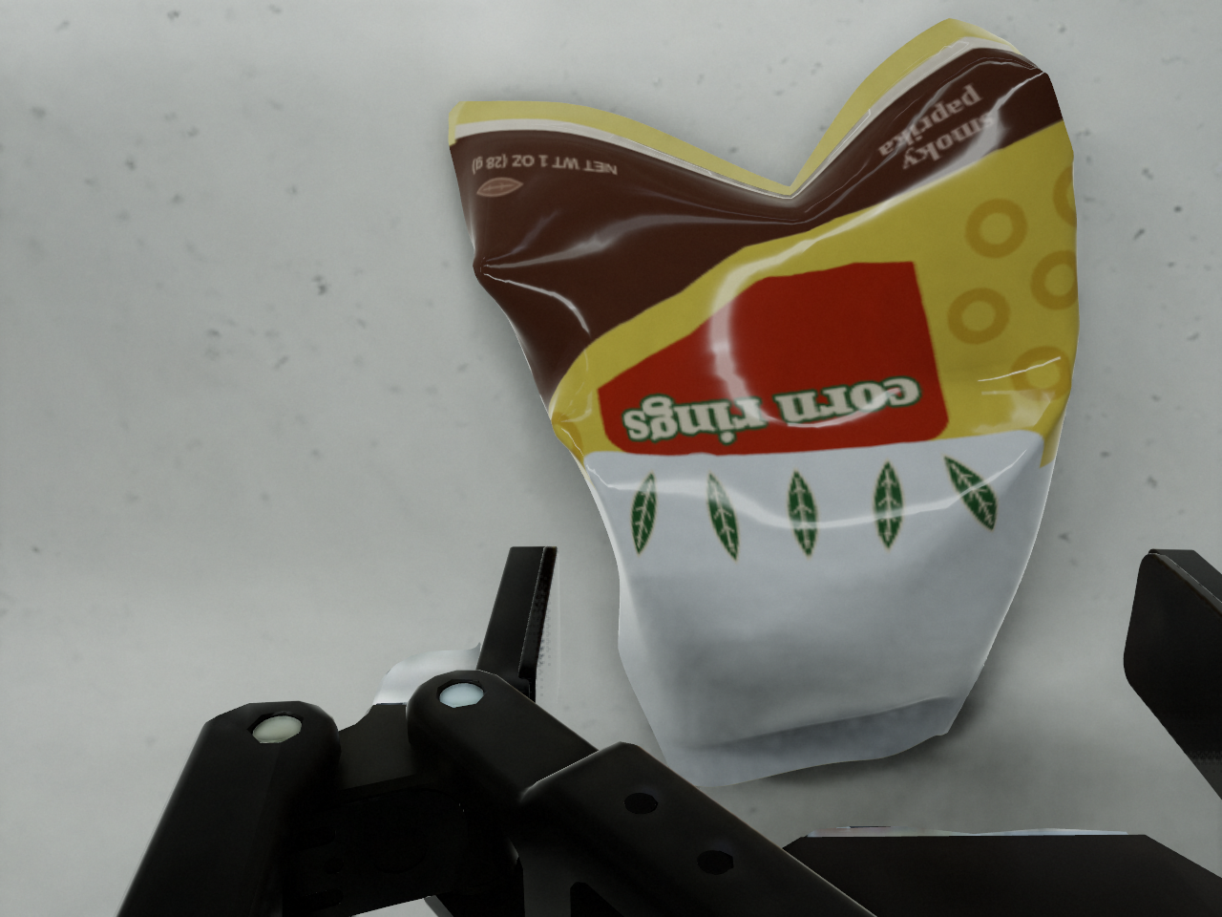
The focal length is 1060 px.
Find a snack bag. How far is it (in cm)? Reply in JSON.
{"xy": [779, 351], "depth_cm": 18.1}
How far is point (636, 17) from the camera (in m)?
0.216
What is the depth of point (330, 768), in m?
0.106
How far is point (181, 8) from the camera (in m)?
0.218
